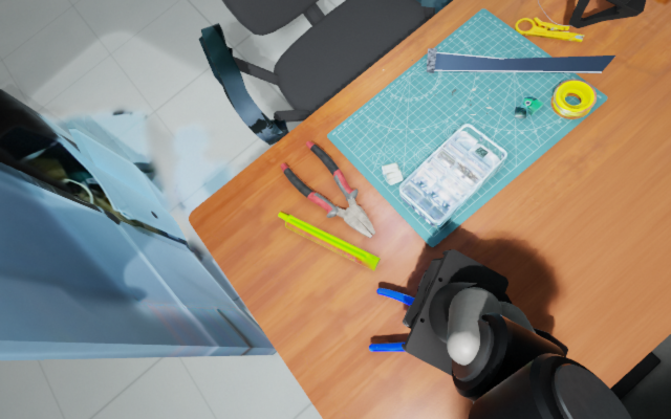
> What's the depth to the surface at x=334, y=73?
roughly 39.7 inches
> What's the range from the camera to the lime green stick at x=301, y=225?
roughly 22.1 inches
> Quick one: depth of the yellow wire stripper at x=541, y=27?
roughly 23.3 inches
